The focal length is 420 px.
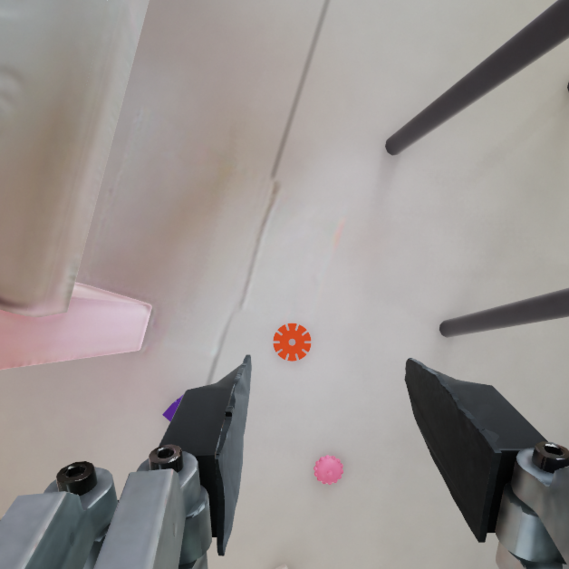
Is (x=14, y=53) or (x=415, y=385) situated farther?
(x=14, y=53)

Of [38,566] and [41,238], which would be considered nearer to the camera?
[38,566]

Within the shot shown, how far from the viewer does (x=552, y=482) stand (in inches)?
2.26

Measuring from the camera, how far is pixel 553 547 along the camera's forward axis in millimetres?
62

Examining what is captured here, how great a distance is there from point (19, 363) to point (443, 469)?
0.688 ft

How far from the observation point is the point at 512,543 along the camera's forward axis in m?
0.06

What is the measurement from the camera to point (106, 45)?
201 millimetres

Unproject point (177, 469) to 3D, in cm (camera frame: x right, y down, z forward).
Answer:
(-1.7, 3.1, 6.4)

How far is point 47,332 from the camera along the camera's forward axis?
0.743ft

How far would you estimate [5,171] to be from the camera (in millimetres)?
189

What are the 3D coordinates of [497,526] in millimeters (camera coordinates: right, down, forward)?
(38, 44, 68)

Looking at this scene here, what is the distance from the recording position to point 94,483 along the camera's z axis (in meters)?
0.06

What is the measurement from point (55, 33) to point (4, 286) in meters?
0.11

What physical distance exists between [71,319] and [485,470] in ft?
0.78

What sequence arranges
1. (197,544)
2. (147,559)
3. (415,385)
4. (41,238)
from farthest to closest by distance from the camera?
(41,238) > (415,385) > (197,544) > (147,559)

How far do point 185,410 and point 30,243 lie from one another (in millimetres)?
141

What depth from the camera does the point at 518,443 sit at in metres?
0.07
